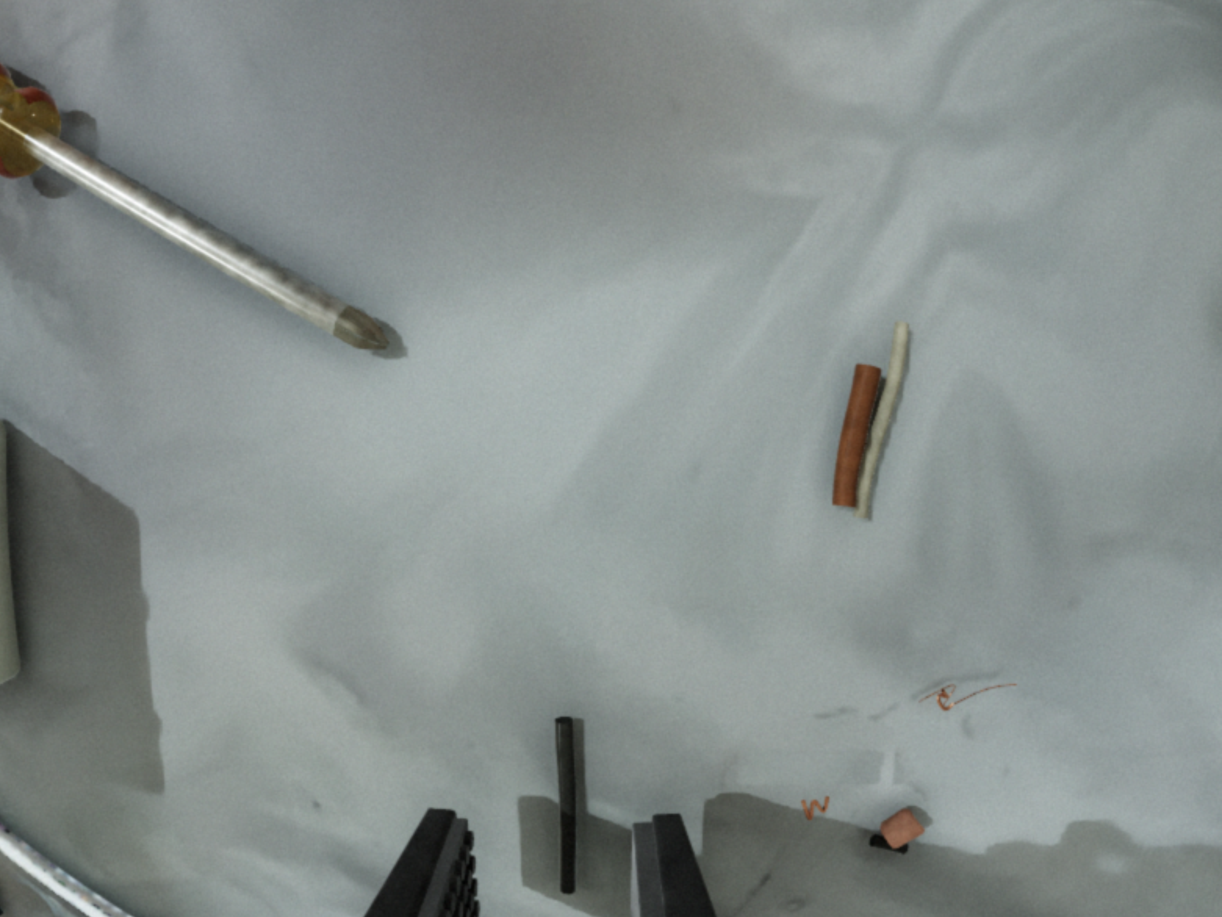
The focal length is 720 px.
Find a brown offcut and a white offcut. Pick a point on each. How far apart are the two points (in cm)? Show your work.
Brown offcut: at (864, 384), depth ≈ 11.2 cm
White offcut: at (862, 484), depth ≈ 11.3 cm
Gap across the image ≈ 1.7 cm
Depth gap = 11.3 - 11.2 = 0.1 cm
Total distance = sqrt(gap across the image^2 + depth gap^2) = sqrt(1.7^2 + 0.1^2) = 1.7 cm
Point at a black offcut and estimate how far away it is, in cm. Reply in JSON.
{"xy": [565, 828], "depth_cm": 11.0}
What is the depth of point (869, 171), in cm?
11.9
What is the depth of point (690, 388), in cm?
11.7
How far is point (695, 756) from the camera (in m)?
0.114
